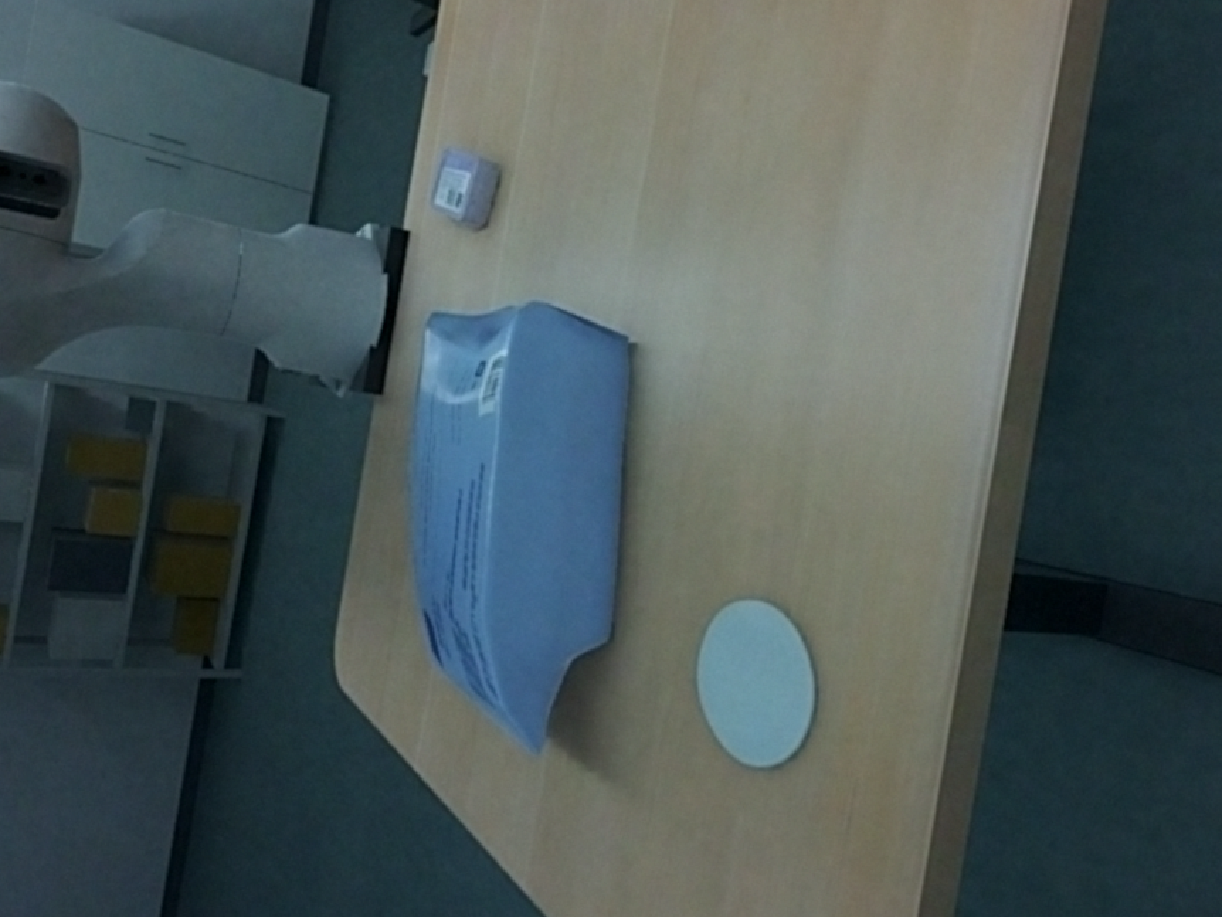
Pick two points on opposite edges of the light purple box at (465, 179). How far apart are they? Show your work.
Physical size ~ 5.4 cm
Edges: (455, 218), (473, 154)
Size in the image = sqrt((473 - 455)**2 + (218 - 154)**2) = 66 px
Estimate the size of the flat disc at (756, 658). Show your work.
Physical size ~ 7.6 cm
Edges: (756, 600), (756, 766)
Size in the image = 766 - 600 = 166 px
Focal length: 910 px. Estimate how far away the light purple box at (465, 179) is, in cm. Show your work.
Depth = focal length * physical size / size in the image = 910 * 5.4 / 66 = 74.5 cm
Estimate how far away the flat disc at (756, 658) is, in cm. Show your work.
Depth = focal length * physical size / size in the image = 910 * 7.6 / 166 = 41.7 cm
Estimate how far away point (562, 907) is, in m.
0.54
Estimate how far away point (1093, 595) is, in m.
0.98
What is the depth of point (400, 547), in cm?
83.0
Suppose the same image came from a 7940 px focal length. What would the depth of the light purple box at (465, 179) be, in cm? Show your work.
Depth = focal length * physical size / size in the image = 7940 * 5.4 / 66 = 649.6 cm
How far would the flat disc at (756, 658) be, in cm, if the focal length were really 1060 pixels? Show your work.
Depth = focal length * physical size / size in the image = 1060 * 7.6 / 166 = 48.5 cm
